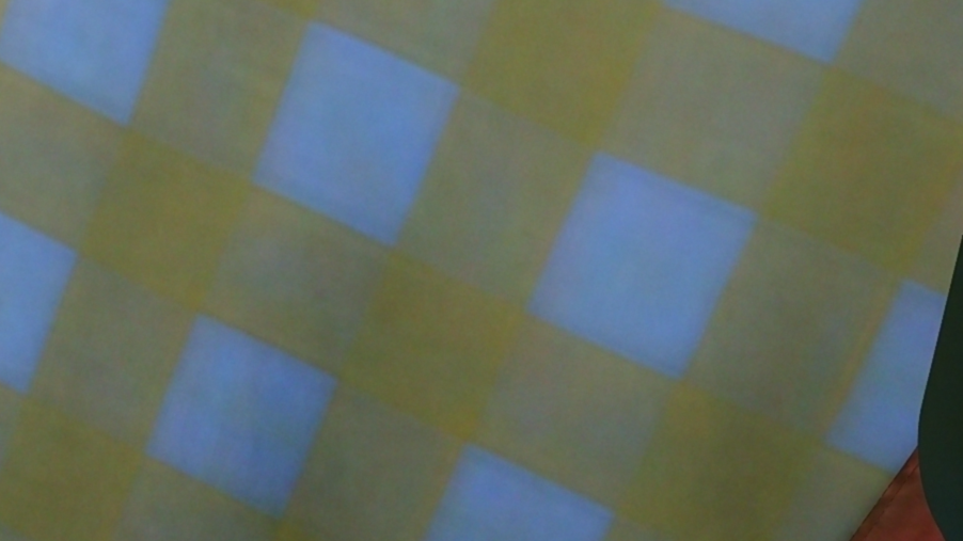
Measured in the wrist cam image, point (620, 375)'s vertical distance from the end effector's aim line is 8.4 cm down.
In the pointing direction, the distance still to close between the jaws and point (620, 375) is 11.7 cm.
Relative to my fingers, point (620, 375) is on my right.
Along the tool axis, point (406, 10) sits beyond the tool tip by 14.8 cm.
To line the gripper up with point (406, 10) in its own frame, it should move 0.2 cm to the left and 3.1 cm down.
